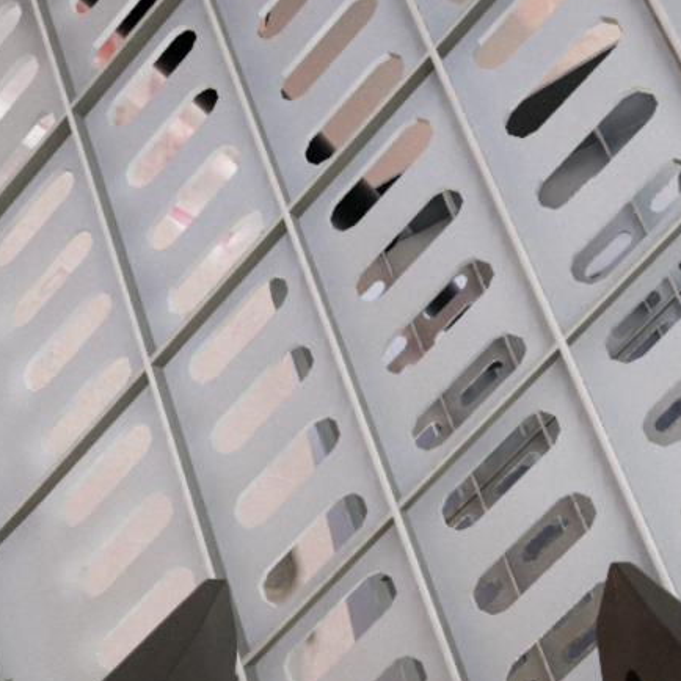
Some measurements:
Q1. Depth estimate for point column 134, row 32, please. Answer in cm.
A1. 21.4 centimeters, roughly.

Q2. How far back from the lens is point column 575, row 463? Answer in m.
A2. About 0.148 meters from the camera.

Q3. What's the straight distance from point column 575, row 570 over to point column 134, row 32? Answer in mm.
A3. 163 millimeters

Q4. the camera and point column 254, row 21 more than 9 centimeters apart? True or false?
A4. true

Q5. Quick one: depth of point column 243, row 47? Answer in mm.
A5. Looks like 206 millimeters.

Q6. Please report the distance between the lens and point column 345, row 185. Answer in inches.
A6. Estimated at 7.3 inches.

